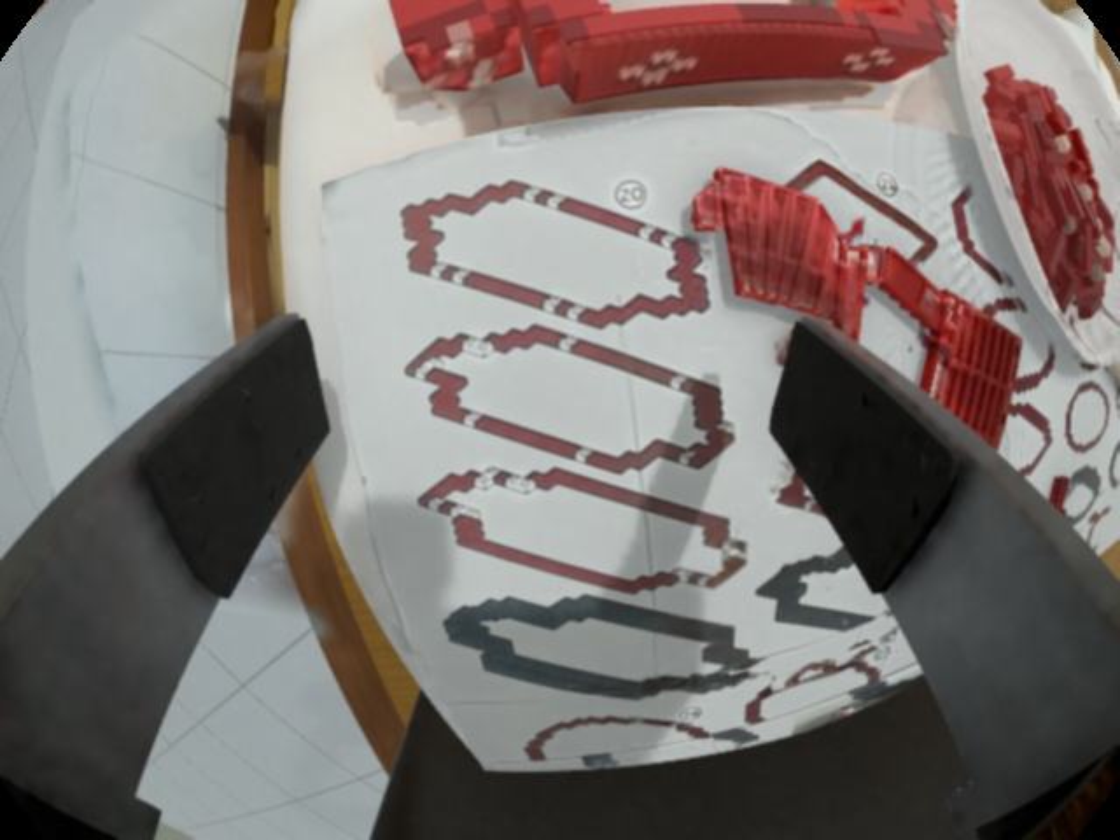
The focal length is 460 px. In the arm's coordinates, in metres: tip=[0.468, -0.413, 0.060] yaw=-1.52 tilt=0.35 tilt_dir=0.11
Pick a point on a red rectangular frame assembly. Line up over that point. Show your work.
Red rectangular frame assembly: pixel (483, 41)
Going straight down, the gripper lands at: (552, 361)
Offset right in the picture ~ -0.015 m
Offset up in the picture ~ 0.073 m
Picture right, in the arm's axes = (cos(yaw), sin(yaw)) = (cos(-1.52), sin(-1.52)) = (0.051, -0.999)
Picture up, in the arm's axes = (-sin(yaw), cos(yaw)) = (0.999, 0.051)
Move = offset right * picture right + offset up * picture up = -0.015 * (0.051, -0.999) + 0.073 * (0.999, 0.051) = (0.072, 0.019) m
Target = tip + move = (0.468, -0.413) + (0.072, 0.019) = (0.540, -0.394) m
Length of the move = sqrt(0.072**2 + 0.019**2) = 0.074 m
Lined up before moving (within 0.02 m)? 0.074 >= 0.02, so no
